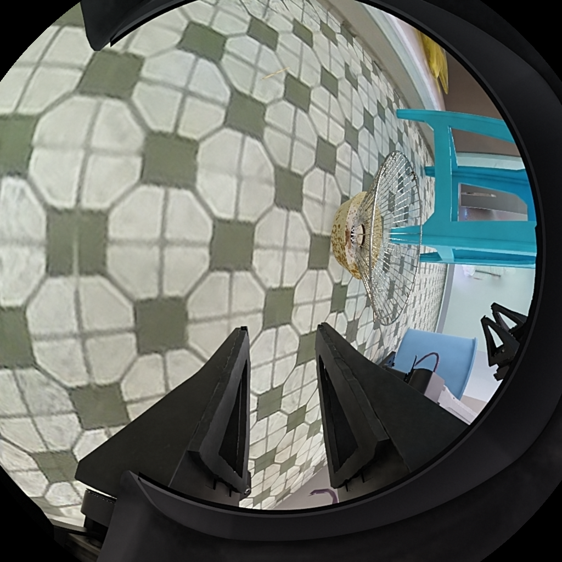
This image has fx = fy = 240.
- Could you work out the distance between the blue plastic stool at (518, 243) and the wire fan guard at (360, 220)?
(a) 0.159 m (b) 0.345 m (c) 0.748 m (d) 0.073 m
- b
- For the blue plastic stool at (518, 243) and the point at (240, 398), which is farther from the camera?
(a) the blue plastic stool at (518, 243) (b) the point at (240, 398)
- a
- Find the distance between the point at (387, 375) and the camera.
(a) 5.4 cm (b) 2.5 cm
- a
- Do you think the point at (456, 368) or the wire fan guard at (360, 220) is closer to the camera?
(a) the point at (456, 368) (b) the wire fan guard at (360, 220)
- b
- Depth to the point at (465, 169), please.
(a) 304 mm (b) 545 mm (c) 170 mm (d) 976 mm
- b
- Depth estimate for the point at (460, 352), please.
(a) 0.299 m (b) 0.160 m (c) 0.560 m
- c
